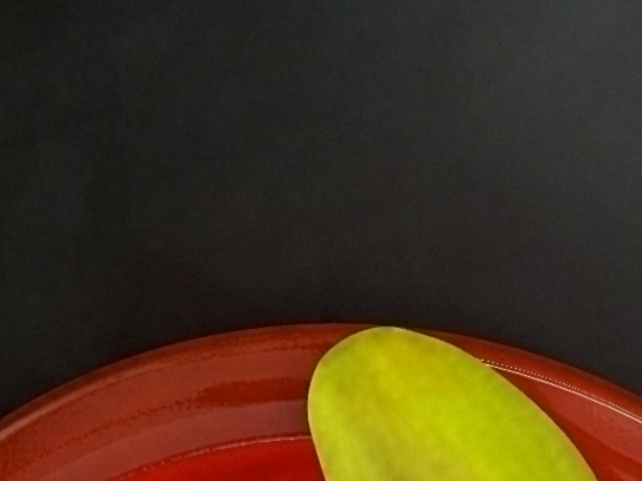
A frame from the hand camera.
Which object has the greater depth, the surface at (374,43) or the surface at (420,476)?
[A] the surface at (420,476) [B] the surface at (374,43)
[B]
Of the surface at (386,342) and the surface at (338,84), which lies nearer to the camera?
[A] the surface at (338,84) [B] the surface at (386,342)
[B]
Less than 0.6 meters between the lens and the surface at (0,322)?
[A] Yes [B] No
[A]
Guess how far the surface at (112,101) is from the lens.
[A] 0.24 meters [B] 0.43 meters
[A]
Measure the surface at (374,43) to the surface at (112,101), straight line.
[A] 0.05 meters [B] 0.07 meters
[A]
